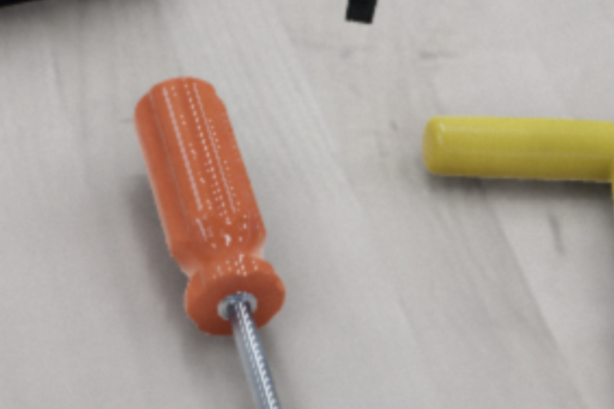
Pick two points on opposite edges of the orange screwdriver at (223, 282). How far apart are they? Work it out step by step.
Real size ≈ 2.6 cm
Edges: (185, 295), (271, 267)
Size in the image = √((271 − 185)² + (295 − 267)²) = 90 px
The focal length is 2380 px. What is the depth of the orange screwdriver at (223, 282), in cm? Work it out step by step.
Depth = focal length × real size / size in the image = 2380 × 2.6 / 90 = 68.8 cm
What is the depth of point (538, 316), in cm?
71.8
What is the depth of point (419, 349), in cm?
70.4
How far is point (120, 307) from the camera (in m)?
0.71
